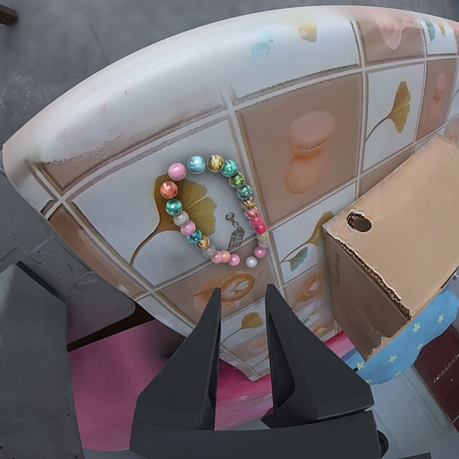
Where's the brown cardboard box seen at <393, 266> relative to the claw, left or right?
right
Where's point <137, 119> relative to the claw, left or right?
left
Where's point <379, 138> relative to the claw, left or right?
right
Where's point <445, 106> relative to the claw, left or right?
right
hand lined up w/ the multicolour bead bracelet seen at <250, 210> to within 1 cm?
no
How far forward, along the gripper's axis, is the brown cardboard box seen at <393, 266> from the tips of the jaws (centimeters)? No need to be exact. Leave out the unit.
3
